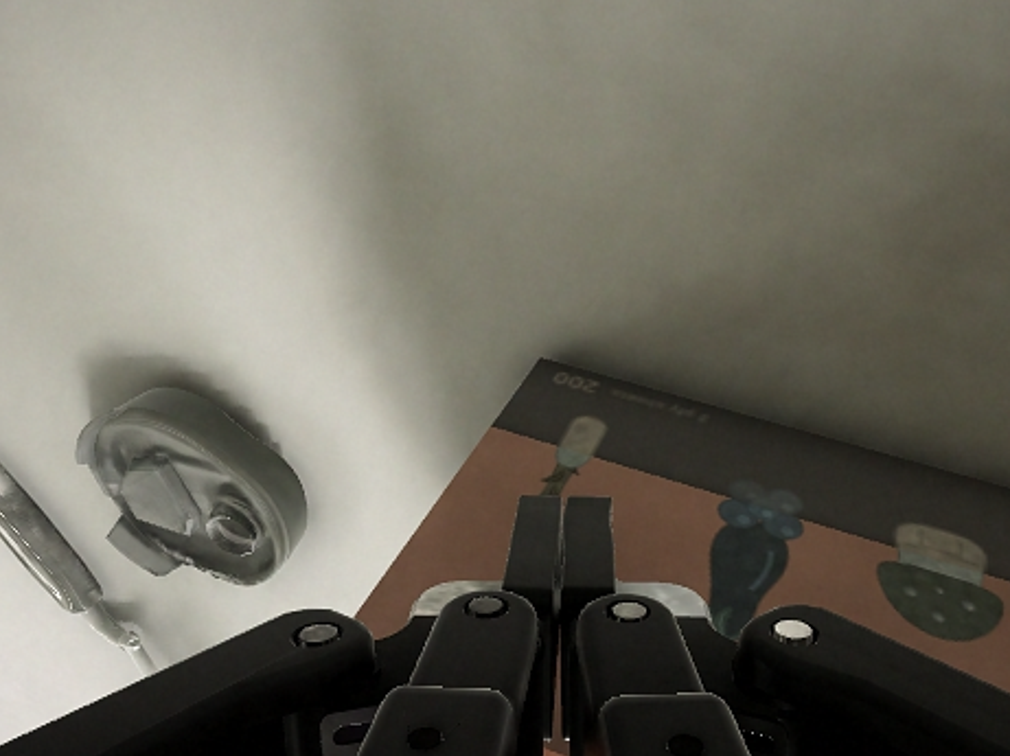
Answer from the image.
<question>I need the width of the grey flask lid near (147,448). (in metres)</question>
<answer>0.088 metres, roughly.</answer>
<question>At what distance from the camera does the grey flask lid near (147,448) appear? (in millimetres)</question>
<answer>Around 335 millimetres.</answer>
